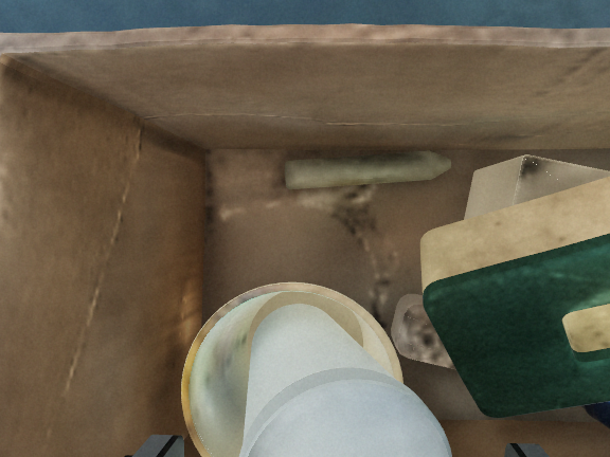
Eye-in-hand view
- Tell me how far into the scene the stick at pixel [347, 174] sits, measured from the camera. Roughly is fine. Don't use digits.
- Twenty-five centimetres.
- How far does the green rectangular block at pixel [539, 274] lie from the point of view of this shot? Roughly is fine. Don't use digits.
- Sixteen centimetres.
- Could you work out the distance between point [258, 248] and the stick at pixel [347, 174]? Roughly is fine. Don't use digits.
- Five centimetres.
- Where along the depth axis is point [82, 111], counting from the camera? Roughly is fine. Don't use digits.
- Fifteen centimetres.
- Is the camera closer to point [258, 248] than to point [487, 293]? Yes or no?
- No.
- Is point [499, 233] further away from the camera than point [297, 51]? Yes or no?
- Yes.
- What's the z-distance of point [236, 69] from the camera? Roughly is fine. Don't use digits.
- Thirteen centimetres.
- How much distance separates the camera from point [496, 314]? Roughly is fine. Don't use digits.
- Seventeen centimetres.
